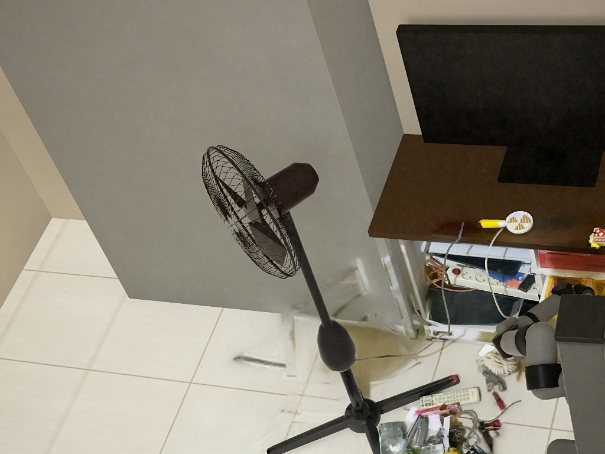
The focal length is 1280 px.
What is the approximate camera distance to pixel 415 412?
4284 millimetres

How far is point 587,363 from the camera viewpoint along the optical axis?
9.569ft

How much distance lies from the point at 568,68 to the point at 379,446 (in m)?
1.38

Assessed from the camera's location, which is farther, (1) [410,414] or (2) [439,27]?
(1) [410,414]

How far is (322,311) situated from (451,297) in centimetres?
61.2

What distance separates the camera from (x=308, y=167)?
3.54 meters

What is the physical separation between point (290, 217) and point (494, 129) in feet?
2.66

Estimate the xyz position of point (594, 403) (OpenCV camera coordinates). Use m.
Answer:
(0.691, 0.418, 3.030)

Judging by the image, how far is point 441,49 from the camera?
3829 millimetres

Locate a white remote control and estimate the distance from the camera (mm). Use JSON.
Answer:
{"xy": [469, 398], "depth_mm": 4266}

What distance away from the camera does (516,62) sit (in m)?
3.78

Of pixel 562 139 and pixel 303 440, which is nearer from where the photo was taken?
pixel 562 139

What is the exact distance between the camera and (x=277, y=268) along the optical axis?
364.2 centimetres

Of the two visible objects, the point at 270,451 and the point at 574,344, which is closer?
the point at 574,344

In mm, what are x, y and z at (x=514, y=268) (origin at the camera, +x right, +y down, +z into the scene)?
(694, 136, 4188)

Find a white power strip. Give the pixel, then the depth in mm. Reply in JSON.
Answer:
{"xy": [454, 275], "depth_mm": 4255}

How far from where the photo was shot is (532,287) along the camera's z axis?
417.7 centimetres

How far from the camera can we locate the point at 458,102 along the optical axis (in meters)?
3.98

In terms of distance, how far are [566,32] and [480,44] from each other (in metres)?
0.26
